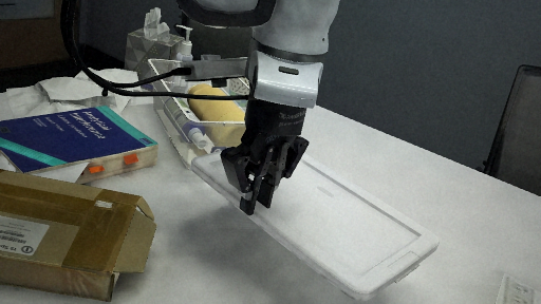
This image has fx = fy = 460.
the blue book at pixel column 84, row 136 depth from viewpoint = 82 cm
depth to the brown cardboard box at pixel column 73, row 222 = 59 cm
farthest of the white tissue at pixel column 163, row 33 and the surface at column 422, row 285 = the white tissue at pixel column 163, row 33
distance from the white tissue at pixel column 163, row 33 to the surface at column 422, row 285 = 84 cm
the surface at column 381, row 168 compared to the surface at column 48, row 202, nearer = the surface at column 48, row 202
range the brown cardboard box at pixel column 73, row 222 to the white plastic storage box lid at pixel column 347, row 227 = 36 cm
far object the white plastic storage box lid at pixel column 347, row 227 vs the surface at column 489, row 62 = the surface at column 489, row 62
